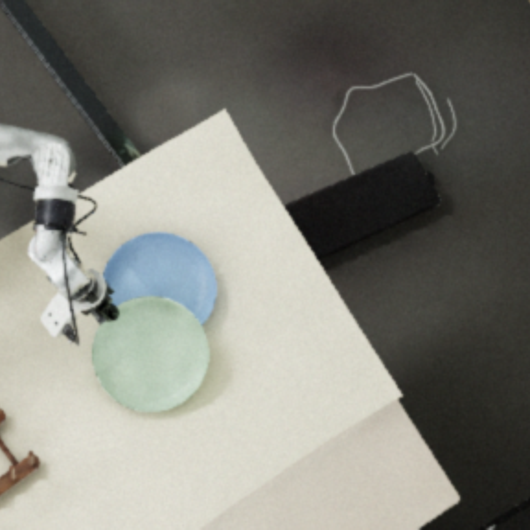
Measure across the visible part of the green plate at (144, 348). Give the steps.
Real size ≈ 19.1 cm
Opposite edges: (92, 354), (209, 354)
Apparent size = 209 − 92 = 117 px
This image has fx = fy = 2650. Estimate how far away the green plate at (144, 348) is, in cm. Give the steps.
Depth = focal length × real size ÷ apparent size = 2650 × 19.1 ÷ 117 = 432.6 cm
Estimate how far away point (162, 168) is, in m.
4.46
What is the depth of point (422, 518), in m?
4.32
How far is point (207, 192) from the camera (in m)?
4.45
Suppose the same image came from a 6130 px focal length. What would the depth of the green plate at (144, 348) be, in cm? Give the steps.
Depth = focal length × real size ÷ apparent size = 6130 × 19.1 ÷ 117 = 1000.7 cm
